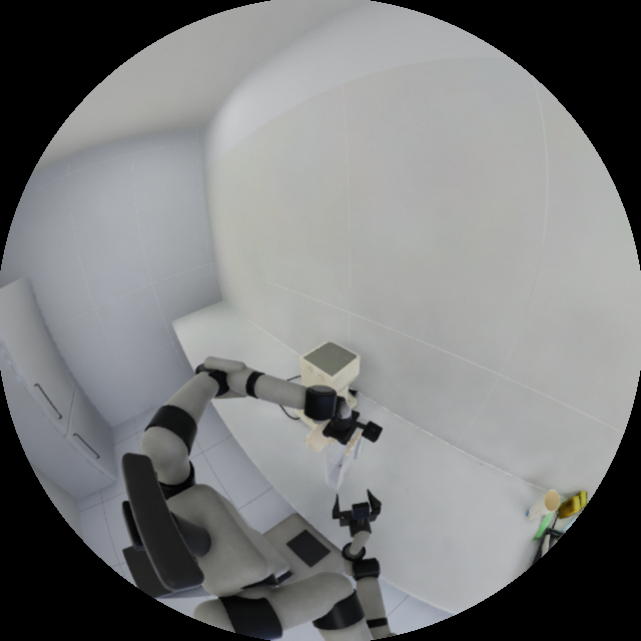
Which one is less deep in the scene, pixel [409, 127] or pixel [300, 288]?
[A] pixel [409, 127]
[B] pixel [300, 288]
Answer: A
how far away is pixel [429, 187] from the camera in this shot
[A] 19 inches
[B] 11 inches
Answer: A
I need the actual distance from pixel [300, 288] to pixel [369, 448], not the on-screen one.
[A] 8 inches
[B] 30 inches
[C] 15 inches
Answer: B
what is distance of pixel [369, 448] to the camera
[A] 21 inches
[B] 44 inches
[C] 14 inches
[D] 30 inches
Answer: D
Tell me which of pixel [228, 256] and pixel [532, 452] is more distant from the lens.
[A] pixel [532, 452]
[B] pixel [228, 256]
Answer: B
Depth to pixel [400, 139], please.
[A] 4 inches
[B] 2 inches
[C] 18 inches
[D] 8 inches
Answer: C
